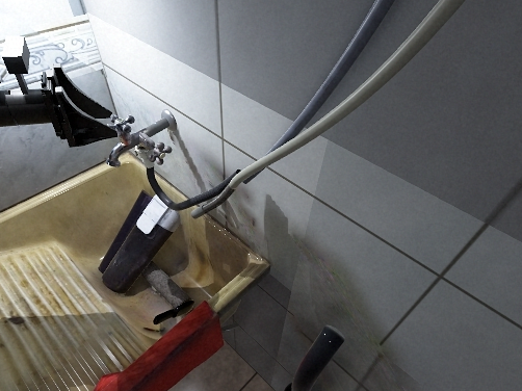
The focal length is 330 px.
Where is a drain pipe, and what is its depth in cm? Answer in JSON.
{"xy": [424, 29], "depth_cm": 28.1}
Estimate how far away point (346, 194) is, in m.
0.484
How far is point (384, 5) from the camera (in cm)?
29.9
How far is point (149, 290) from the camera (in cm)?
103.1
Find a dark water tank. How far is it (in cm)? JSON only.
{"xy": [120, 275], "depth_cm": 96.6}
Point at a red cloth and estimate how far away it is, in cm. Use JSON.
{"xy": [150, 372], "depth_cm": 60.7}
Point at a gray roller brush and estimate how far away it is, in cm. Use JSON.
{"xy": [175, 296], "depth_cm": 96.2}
